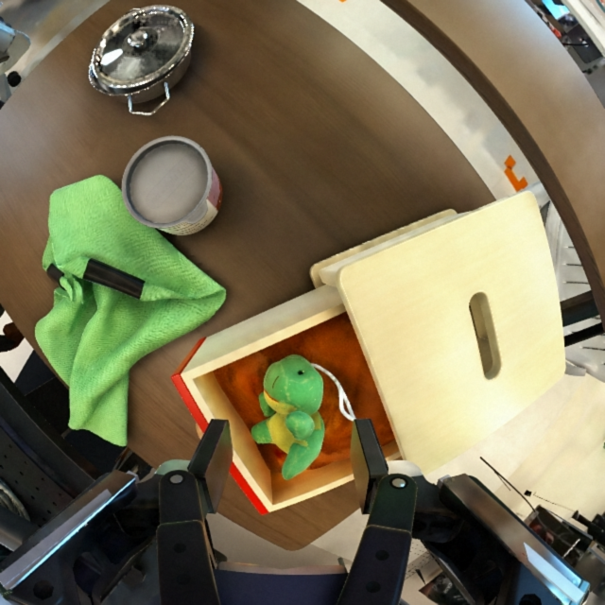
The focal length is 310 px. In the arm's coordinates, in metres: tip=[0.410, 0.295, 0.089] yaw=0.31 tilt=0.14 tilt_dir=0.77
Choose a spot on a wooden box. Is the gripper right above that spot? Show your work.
Wooden box: pixel (430, 282)
Going straight down, the gripper lands at: (285, 405)
Error right in the picture ~ 0.076 m
Error up in the picture ~ 0.065 m
Picture right, in the arm's axes = (cos(yaw), sin(yaw)) = (cos(0.31), sin(0.31)) = (0.952, 0.305)
Picture up, in the arm's axes = (-sin(yaw), cos(yaw)) = (-0.305, 0.952)
Move = error right * picture right + error up * picture up = 0.076 * (0.952, 0.305) + 0.065 * (-0.305, 0.952) = (0.053, 0.085) m
New position = tip + move = (0.410, 0.295) + (0.053, 0.085) = (0.463, 0.380) m
Distance to move = sqrt(0.053**2 + 0.085**2) = 0.100 m
Lined up (within 0.02 m)? 0.100 >= 0.02, so no
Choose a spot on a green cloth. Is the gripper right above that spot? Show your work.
Green cloth: pixel (95, 330)
Going straight down, the gripper lands at: (285, 405)
Error right in the picture ~ -0.152 m
Error up in the picture ~ 0.024 m
Picture right, in the arm's axes = (cos(yaw), sin(yaw)) = (cos(0.31), sin(0.31)) = (0.952, 0.305)
Picture up, in the arm's axes = (-sin(yaw), cos(yaw)) = (-0.305, 0.952)
Move = error right * picture right + error up * picture up = -0.152 * (0.952, 0.305) + 0.024 * (-0.305, 0.952) = (-0.152, -0.024) m
New position = tip + move = (0.410, 0.295) + (-0.152, -0.024) = (0.258, 0.271) m
Distance to move = sqrt((-0.152)**2 + (-0.024)**2) = 0.154 m
Lined up (within 0.02 m)? 0.154 >= 0.02, so no
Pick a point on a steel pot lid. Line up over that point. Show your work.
Steel pot lid: pixel (155, 42)
Going straight down, the gripper lands at: (285, 405)
Error right in the picture ~ -0.110 m
Error up in the picture ~ 0.275 m
Picture right, in the arm's axes = (cos(yaw), sin(yaw)) = (cos(0.31), sin(0.31)) = (0.952, 0.305)
Picture up, in the arm's axes = (-sin(yaw), cos(yaw)) = (-0.305, 0.952)
Move = error right * picture right + error up * picture up = -0.110 * (0.952, 0.305) + 0.275 * (-0.305, 0.952) = (-0.189, 0.228) m
New position = tip + move = (0.410, 0.295) + (-0.189, 0.228) = (0.221, 0.523) m
Distance to move = sqrt((-0.189)**2 + 0.228**2) = 0.296 m
Lined up already (within 0.02 m)? 0.296 >= 0.02, so no
